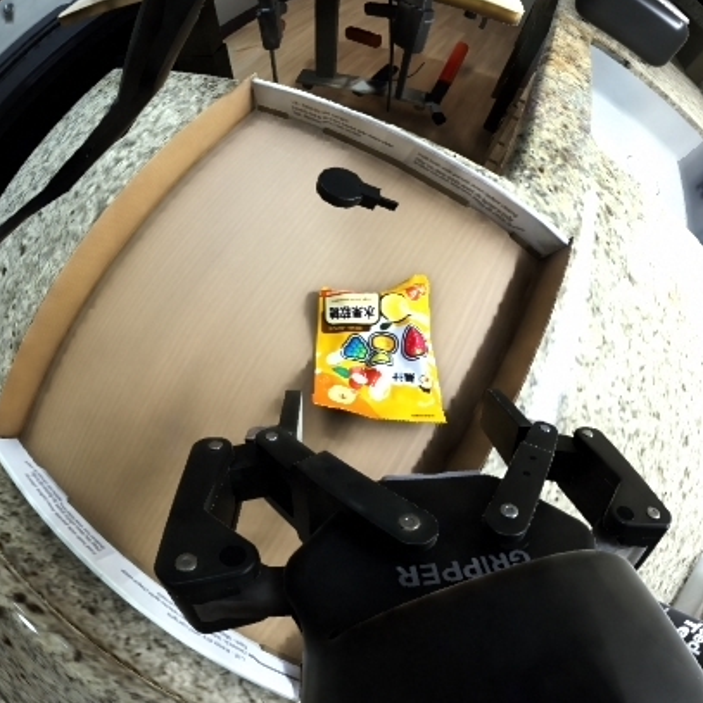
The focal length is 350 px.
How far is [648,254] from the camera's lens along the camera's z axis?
0.934 ft

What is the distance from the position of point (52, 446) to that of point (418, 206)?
1.212 ft

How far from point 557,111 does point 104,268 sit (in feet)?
1.782

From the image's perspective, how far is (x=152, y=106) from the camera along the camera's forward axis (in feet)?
0.927

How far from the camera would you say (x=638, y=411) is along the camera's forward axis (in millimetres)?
247

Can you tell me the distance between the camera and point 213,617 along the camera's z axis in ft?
0.197

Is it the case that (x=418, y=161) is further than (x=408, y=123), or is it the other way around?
(x=408, y=123)

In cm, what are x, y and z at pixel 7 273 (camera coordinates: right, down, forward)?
(-37.0, -8.8, 23.4)

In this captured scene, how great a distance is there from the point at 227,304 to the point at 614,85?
3.346 feet

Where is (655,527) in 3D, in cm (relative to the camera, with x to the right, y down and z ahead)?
(8.7, 4.9, 6.2)

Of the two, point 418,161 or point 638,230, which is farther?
point 638,230

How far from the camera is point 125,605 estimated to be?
0.543ft

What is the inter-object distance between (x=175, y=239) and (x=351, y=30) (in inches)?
15.19

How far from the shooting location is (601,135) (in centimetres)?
52.2

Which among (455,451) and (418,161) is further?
(418,161)

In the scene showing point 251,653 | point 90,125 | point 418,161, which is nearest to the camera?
point 251,653

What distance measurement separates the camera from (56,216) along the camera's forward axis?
9.82 inches

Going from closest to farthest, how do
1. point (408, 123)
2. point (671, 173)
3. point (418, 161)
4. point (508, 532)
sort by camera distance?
point (508, 532)
point (418, 161)
point (671, 173)
point (408, 123)

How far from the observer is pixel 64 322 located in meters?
0.221

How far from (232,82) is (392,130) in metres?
0.217

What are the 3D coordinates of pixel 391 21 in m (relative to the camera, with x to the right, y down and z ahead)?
(0.050, -0.408, 0.288)

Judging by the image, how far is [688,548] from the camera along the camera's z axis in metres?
0.220

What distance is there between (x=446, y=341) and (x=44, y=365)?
333 mm
